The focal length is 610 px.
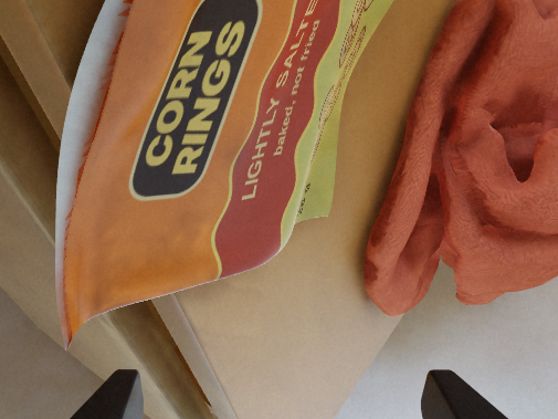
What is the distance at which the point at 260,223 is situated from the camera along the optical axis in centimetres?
19.5

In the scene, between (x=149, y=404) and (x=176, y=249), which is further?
(x=149, y=404)

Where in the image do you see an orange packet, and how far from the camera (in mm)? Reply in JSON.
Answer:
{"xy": [196, 192], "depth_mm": 169}

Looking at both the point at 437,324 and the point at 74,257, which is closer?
the point at 74,257

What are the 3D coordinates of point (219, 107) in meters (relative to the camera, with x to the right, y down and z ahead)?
(-0.015, -0.026, 0.154)

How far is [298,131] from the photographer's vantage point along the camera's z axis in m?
0.188

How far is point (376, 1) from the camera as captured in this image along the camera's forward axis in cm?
20.0

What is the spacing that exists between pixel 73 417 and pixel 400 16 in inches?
8.45

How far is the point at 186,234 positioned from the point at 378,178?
156 mm

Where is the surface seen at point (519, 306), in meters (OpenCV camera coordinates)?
(0.206, 0.083, 0.534)

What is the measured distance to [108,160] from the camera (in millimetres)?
142

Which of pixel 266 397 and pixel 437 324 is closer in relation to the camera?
pixel 266 397

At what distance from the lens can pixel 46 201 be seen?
0.651ft

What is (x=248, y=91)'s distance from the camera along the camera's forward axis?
0.156 metres

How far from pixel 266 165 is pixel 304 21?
4.6 centimetres

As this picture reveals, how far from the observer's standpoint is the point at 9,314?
0.594 meters

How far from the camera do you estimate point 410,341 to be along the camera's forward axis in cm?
52.6

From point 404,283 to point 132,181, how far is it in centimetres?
25.8
